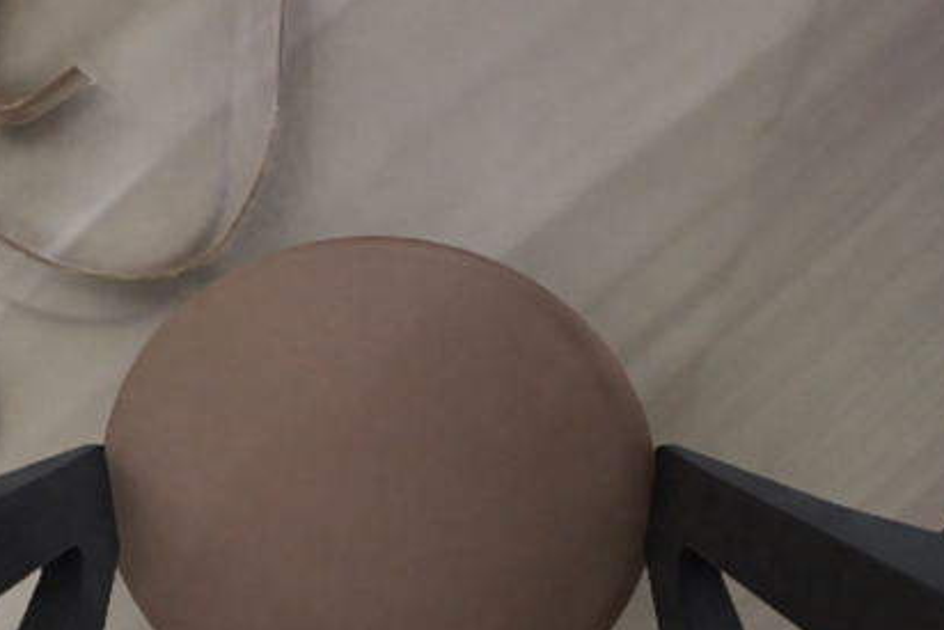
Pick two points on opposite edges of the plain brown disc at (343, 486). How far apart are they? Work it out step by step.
Real span: about 7.1 cm
Opposite edges: (109, 486), (653, 486)
Apparent span = 653 - 109 = 544 px
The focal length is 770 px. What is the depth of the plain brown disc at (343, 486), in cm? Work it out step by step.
Depth = focal length * real span / apparent span = 770 * 7.1 / 544 = 10.0 cm
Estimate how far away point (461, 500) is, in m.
0.10
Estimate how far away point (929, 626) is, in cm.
4.0
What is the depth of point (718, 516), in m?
0.07
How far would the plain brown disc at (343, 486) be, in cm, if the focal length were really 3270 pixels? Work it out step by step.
Depth = focal length * real span / apparent span = 3270 * 7.1 / 544 = 42.7 cm
